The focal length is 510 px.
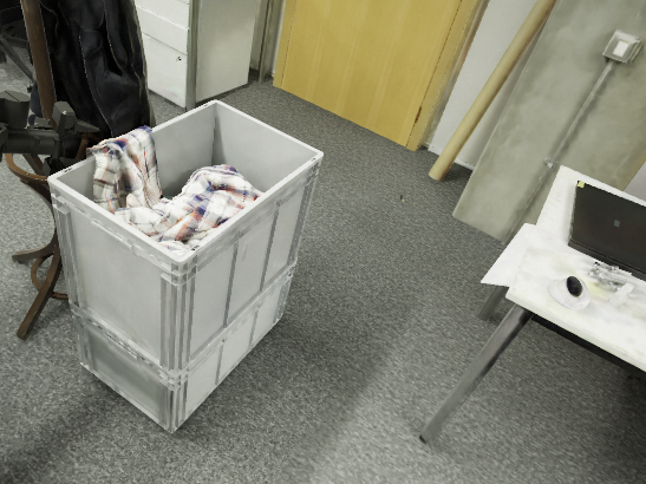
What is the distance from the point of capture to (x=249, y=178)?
63.28 inches

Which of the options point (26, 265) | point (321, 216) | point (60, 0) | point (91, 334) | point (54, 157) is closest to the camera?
point (54, 157)

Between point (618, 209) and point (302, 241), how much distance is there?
121.6 centimetres

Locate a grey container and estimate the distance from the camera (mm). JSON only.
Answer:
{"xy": [174, 312], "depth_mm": 1135}

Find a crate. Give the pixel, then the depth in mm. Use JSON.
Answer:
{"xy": [119, 370], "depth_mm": 1458}

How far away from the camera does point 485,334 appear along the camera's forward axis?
2.084 m

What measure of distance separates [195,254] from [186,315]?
20.8 centimetres

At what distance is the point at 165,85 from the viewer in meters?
2.829

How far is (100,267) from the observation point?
3.947ft

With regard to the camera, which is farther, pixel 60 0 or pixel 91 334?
pixel 91 334

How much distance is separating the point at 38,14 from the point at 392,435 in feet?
5.111

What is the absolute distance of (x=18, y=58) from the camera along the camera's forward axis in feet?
8.699

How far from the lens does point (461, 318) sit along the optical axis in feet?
6.966

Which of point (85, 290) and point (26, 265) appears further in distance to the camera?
point (26, 265)

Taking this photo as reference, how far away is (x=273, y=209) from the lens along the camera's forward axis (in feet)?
4.309

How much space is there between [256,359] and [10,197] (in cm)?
126.8

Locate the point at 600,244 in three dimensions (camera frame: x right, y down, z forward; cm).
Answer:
(72.9, 0.8, 135.8)

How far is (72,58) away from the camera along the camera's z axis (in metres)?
1.338

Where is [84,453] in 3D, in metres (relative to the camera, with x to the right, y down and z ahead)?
(-0.669, 0.594, 1.391)
